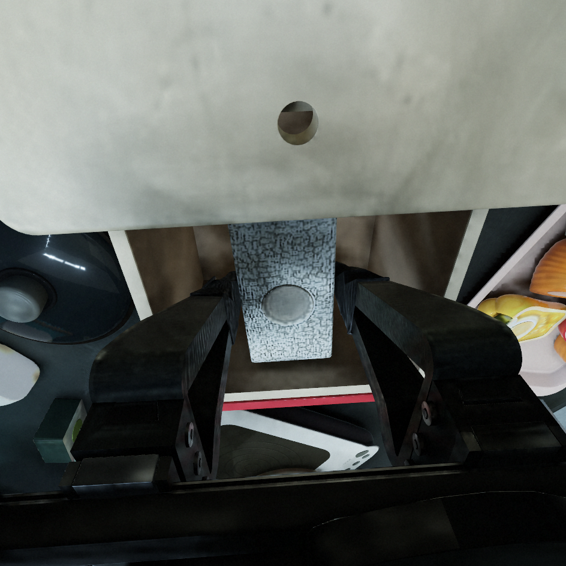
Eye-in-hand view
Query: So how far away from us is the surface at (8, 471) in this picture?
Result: Approx. 0.363 m.
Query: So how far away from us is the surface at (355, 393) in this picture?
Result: Approx. 0.152 m.
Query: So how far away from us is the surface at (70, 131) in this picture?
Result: Approx. 0.073 m.
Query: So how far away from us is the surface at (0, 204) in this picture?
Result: Approx. 0.081 m.
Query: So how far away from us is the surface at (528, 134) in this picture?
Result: Approx. 0.079 m.
